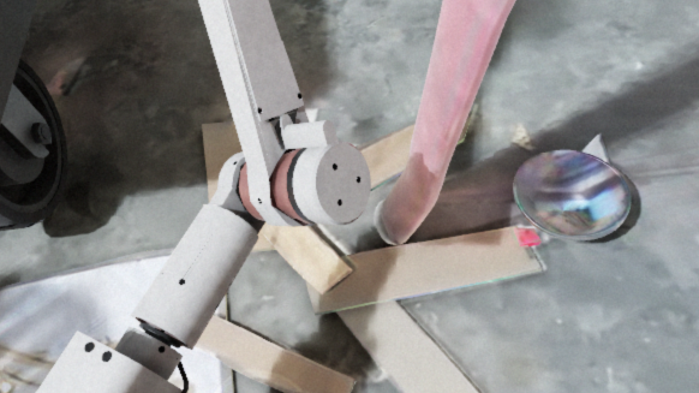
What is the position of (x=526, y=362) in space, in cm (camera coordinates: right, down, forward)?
(14.5, 13.5, 44.6)

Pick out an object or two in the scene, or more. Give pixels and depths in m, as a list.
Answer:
- pinkish-red scrap (523,236): 0.494 m
- shiny round dish (548,191): 0.520 m
- long pink strip (454,64): 0.281 m
- cardboard strip (380,338): 0.460 m

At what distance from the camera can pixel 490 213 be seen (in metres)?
0.52

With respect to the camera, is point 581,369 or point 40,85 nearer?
point 581,369

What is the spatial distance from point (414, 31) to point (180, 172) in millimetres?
322

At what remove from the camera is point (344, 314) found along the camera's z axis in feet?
1.55

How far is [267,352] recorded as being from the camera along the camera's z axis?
46.0 cm

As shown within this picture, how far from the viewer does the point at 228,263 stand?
1.032 feet

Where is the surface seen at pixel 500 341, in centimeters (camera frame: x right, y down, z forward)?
(12.6, 12.2, 45.6)

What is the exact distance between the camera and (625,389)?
16.87 inches

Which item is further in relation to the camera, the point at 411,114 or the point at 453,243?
the point at 411,114

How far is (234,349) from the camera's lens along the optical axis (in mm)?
462

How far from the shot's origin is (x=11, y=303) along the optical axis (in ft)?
1.67

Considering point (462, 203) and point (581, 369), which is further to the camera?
point (462, 203)

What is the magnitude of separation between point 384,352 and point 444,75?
0.25 meters

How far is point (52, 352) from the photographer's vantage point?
480 mm

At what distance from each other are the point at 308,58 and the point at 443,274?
317mm

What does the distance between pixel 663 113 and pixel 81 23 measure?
0.72 meters
